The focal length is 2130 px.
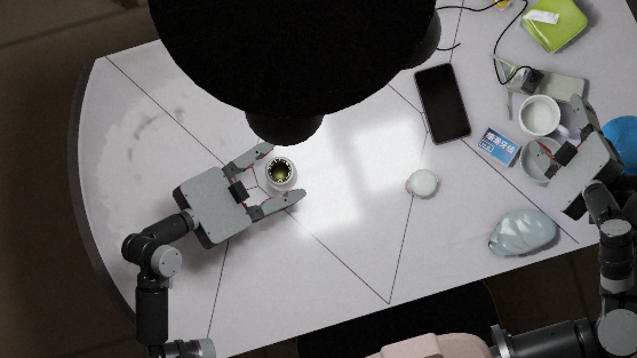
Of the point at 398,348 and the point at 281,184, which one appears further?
the point at 281,184

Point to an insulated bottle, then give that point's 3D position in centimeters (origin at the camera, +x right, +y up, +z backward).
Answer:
[279,170], at (-8.4, 1.7, -459.3)

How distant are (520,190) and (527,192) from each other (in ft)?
0.05

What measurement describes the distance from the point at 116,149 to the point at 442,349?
983mm

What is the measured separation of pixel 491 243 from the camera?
4.57 metres

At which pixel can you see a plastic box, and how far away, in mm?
(502, 146), 4559 mm

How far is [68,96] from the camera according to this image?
5370 millimetres

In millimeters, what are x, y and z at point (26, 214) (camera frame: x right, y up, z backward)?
(-735, -89, -5352)

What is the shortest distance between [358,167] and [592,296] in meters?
0.98

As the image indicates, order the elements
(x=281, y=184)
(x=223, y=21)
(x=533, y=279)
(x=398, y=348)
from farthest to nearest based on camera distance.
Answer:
(x=533, y=279) > (x=281, y=184) > (x=398, y=348) > (x=223, y=21)

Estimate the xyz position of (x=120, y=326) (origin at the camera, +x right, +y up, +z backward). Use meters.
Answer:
(-0.496, -0.370, -5.326)

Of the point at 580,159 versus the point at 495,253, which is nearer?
the point at 580,159

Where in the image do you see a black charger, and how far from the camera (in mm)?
(528, 82), 4493 mm

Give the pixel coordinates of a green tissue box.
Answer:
(560, 33)

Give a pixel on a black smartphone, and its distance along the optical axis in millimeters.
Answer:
[440, 96], 4588 millimeters

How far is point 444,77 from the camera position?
4591 millimetres

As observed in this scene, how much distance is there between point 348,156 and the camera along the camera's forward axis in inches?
181.03

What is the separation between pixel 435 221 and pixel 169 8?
6.545ft

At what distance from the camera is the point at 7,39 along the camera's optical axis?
17.665 feet

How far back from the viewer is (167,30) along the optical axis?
2659 millimetres

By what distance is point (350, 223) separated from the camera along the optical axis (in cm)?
458.8

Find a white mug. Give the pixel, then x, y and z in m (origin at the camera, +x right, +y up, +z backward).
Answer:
[532, 119], at (0.461, 0.128, -4.586)

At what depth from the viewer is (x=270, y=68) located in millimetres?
2652
